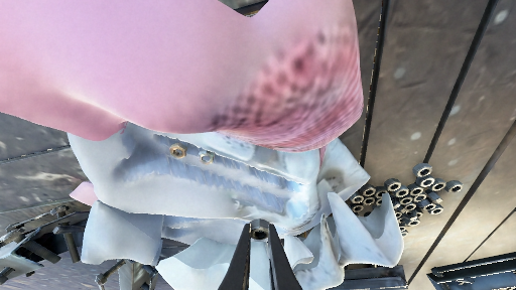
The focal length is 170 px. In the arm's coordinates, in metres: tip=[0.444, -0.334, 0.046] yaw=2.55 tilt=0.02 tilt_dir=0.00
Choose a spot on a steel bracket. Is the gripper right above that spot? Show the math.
Steel bracket: at (12, 265)
Spot straight below the gripper: (259, 167)
Error right in the image ≈ -0.269 m
Error up in the image ≈ -0.107 m
Image right, in the arm's axes = (cos(yaw), sin(yaw)) = (cos(2.55), sin(2.55)) = (-0.830, 0.558)
Image up, in the arm's axes = (-sin(yaw), cos(yaw)) = (-0.558, -0.830)
Move = error right · image right + error up · image up = -0.269 · (-0.830, 0.558) + (-0.107) · (-0.558, -0.830) = (0.283, -0.061) m
New position = tip + move = (0.444, -0.334) + (0.283, -0.061) = (0.727, -0.395) m
Length of the move = √(0.283² + (-0.061)²) = 0.289 m
Lined up (within 0.02 m)? 0.289 ≥ 0.02, so no
